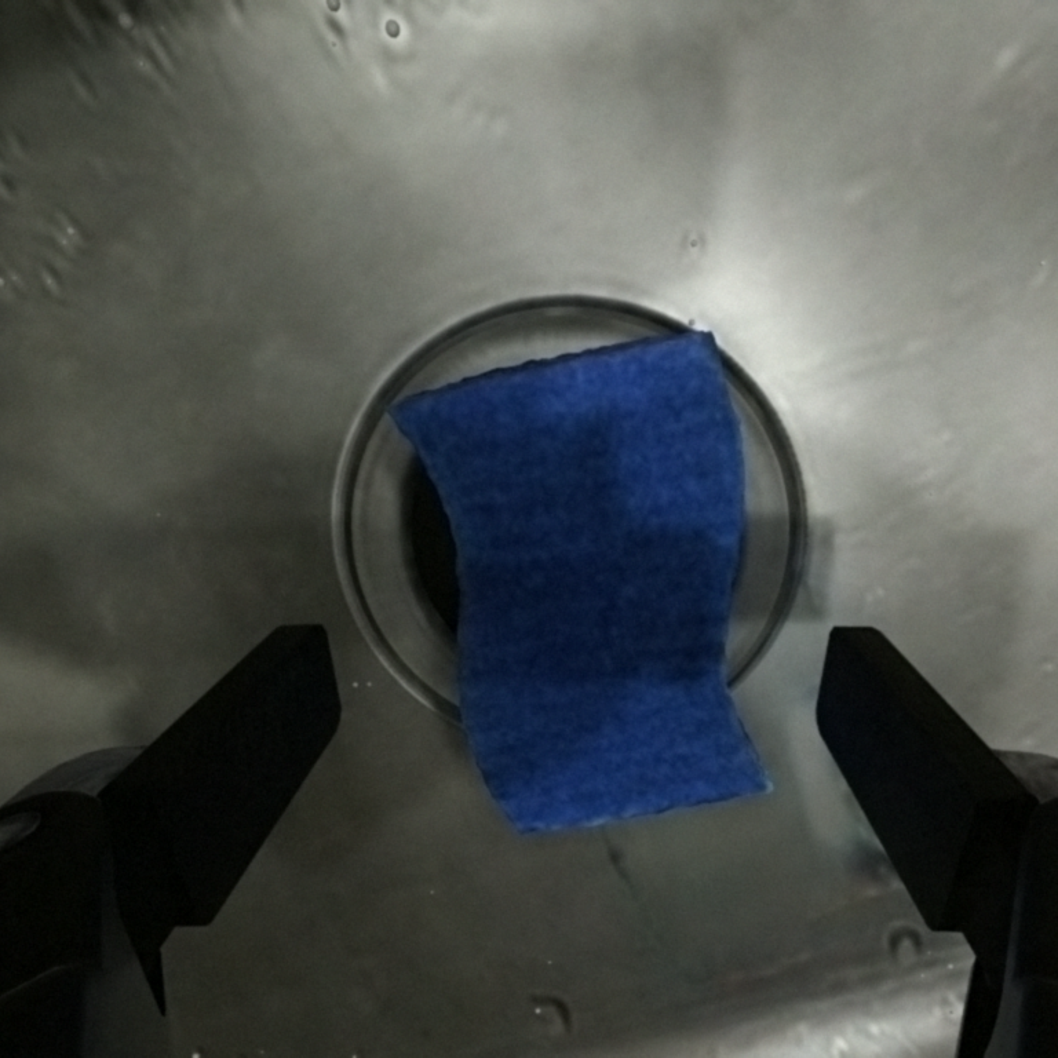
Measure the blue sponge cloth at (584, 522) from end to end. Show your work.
Actual size ≈ 11.1 cm
Endpoints: (551, 358), (643, 815)
Size in pixels = √((643 − 551)² + (815 − 358)²) = 466 px
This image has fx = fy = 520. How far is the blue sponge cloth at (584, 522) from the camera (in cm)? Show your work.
Depth = focal length × actual size ÷ size in pixels = 520 × 11.1 ÷ 466 = 12.4 cm
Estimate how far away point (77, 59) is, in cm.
10.0
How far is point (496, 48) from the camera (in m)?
0.102
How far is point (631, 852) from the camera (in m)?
0.153
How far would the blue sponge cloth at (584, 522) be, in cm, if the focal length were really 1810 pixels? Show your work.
Depth = focal length × actual size ÷ size in pixels = 1810 × 11.1 ÷ 466 = 43.1 cm
